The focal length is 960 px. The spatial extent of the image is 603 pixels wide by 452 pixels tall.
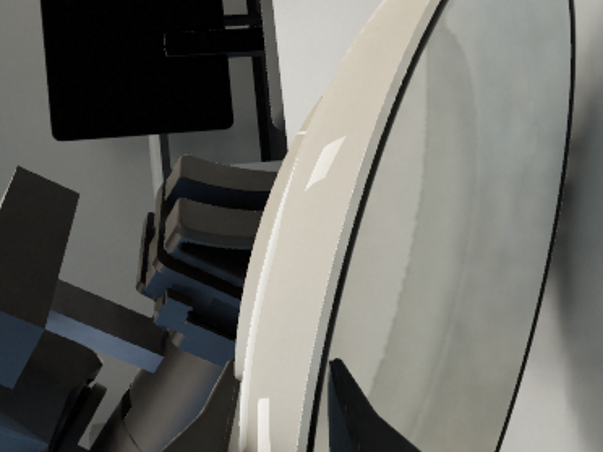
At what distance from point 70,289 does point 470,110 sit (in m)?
0.152

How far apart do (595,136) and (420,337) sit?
0.079 m

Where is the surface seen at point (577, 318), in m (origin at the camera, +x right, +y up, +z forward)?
(0.088, -0.029, 0.307)

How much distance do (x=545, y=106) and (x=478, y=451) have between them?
108 millimetres

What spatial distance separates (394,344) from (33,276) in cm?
11.7

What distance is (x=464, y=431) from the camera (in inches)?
11.89

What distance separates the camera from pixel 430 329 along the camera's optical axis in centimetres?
28.8

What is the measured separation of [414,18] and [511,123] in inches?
5.29

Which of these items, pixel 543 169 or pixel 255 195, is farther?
pixel 255 195

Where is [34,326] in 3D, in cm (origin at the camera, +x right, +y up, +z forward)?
(-7.9, -3.0, 27.8)

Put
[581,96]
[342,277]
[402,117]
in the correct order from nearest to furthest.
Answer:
[342,277], [402,117], [581,96]

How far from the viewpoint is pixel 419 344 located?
280 mm

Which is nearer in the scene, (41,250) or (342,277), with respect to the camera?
(342,277)

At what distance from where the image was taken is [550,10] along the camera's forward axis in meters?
0.260

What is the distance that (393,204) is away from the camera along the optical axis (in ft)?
0.768

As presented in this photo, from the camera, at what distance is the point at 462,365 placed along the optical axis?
1.007 feet

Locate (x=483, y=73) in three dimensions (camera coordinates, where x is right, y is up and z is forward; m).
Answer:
(0.051, 0.043, 0.270)

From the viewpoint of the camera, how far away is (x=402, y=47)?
0.523 ft

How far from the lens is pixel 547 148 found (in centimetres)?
29.8

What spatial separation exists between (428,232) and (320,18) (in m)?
0.395

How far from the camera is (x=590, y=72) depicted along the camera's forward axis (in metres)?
0.286

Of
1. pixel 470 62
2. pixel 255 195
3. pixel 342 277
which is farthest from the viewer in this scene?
pixel 255 195
